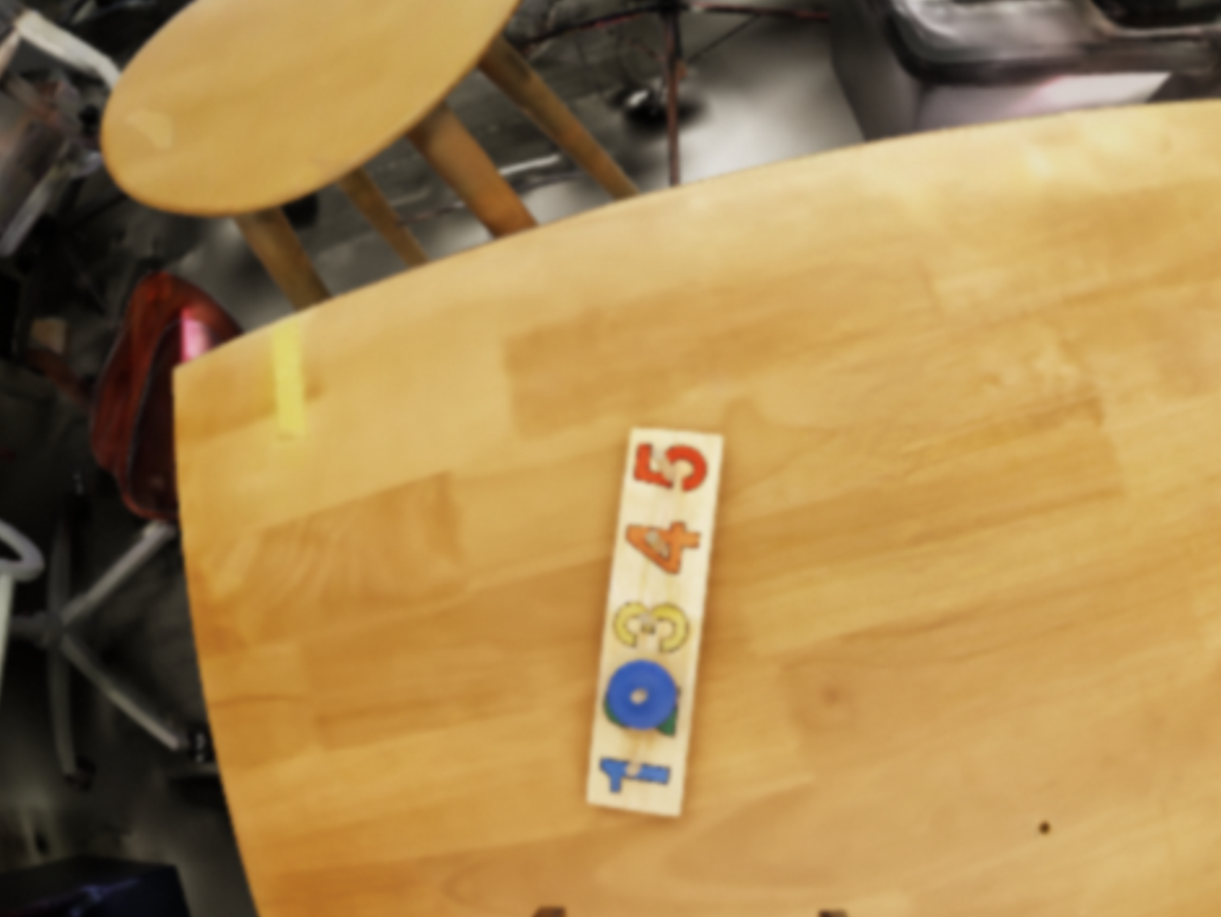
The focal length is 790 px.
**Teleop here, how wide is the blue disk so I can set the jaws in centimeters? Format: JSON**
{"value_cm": 3.8}

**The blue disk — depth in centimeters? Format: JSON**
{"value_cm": 41.4}

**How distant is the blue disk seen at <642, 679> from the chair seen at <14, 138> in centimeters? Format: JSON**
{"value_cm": 167.3}

